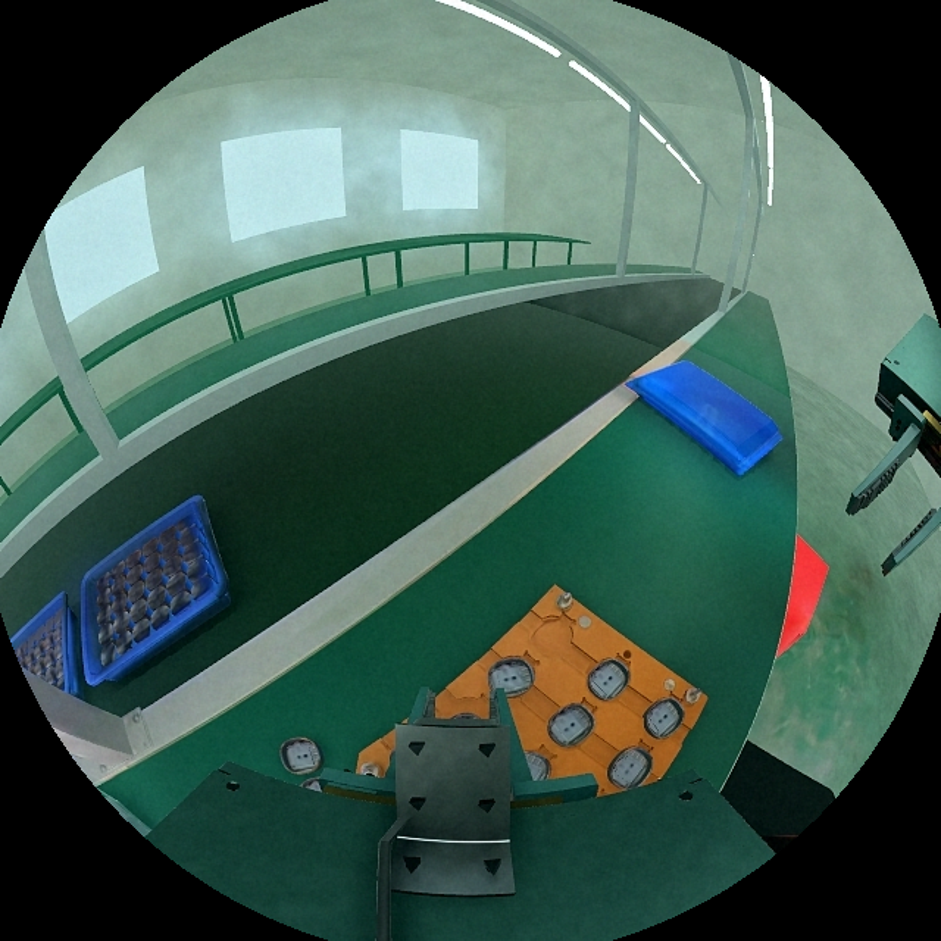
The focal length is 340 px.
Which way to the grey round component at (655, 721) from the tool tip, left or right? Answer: Right
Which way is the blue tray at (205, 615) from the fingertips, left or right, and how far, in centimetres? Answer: 25.1 centimetres left
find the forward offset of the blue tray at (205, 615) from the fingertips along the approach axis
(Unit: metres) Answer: Roughly 0.089 metres
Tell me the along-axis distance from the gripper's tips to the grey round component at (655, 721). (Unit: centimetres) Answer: Roughly 1.0 centimetres
